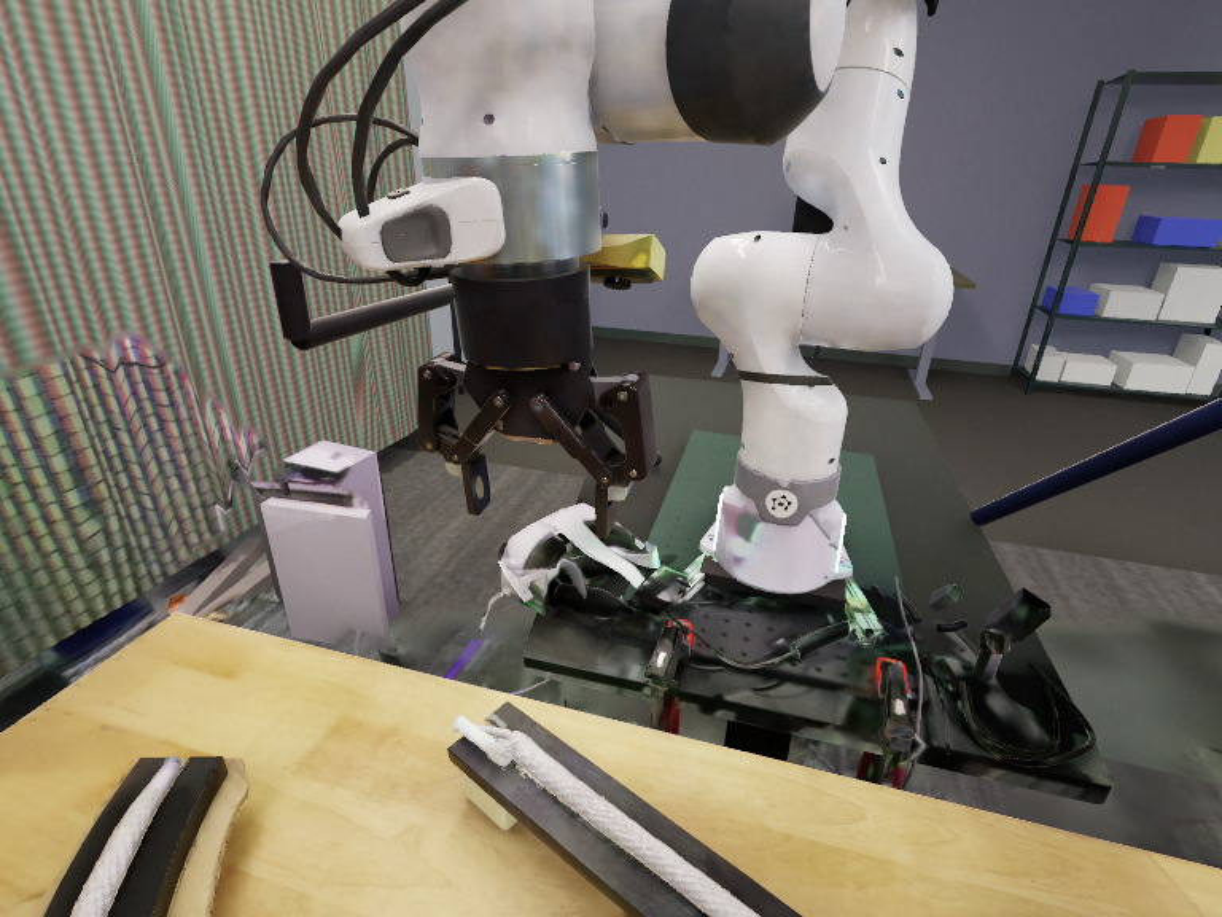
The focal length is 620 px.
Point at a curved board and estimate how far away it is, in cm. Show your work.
Location: (182, 858)
Edge pixels: (146, 829), (224, 852)
Apparent size = √((224 − 146)² + (852 − 829)²) = 81 px
Real size ≈ 5.4 cm
Depth = focal length × real size ÷ apparent size = 620 × 5.4 ÷ 81 = 41.3 cm
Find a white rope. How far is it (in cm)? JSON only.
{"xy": [583, 801], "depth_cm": 45.6}
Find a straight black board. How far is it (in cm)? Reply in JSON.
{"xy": [517, 787], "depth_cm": 47.9}
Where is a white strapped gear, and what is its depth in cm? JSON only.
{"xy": [573, 537], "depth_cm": 74.0}
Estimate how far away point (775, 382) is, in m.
0.641
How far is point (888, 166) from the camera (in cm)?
58.8
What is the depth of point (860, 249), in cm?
57.6
